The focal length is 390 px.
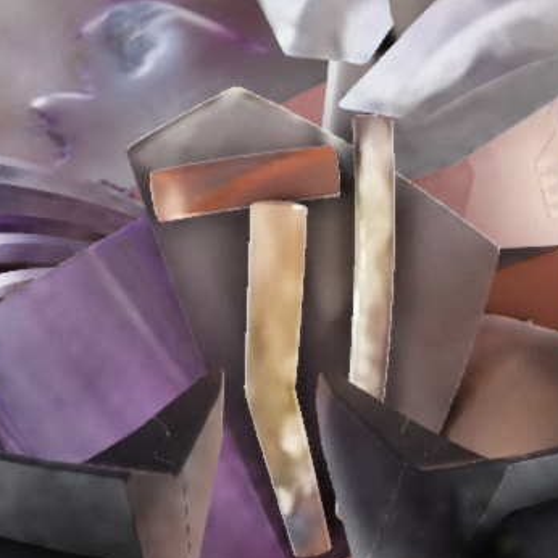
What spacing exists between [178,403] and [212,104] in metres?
0.10

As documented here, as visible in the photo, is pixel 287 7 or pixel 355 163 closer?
pixel 355 163

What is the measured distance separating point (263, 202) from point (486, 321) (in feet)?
0.74

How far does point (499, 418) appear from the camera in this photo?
0.483 ft

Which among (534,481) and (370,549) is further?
(370,549)

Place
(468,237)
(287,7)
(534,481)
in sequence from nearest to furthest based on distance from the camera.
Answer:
(534,481) → (468,237) → (287,7)

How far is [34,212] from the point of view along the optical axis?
31.3cm

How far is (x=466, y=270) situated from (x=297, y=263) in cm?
7.5

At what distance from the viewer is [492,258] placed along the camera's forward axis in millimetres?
151

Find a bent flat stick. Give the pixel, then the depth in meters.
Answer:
(278, 223), 0.124 meters

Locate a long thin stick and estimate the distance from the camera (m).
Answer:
(379,226), 0.135 m

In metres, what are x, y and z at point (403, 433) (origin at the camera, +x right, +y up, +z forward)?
(0.025, -0.029, 0.070)

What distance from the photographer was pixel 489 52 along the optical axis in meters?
0.17

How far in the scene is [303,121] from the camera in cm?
13.5

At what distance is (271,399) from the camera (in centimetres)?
13.3

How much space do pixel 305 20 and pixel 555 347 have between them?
22.5cm

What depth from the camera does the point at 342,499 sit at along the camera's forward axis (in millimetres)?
82

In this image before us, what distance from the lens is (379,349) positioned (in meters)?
0.14

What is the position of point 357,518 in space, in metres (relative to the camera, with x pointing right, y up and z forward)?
(0.018, -0.051, 0.073)
